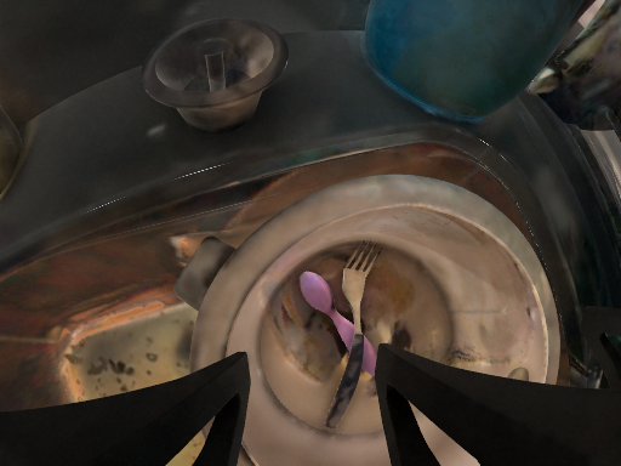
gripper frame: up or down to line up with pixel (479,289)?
Down
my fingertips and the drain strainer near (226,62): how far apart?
About 146 mm
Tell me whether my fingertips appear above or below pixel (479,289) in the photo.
Below
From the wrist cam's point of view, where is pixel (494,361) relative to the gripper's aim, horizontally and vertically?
Right: 145 mm, then down: 69 mm
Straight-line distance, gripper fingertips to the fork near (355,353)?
About 153 mm
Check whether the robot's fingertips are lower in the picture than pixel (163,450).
Nope
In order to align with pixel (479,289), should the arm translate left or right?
Right
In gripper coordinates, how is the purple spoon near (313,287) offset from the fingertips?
Right: 2 mm, then down: 31 mm, then forward: 158 mm
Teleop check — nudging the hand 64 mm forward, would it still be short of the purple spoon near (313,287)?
Yep
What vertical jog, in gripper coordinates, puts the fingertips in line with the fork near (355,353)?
Down: 82 mm
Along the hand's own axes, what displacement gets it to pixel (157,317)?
Left: 150 mm, then down: 60 mm, then forward: 133 mm
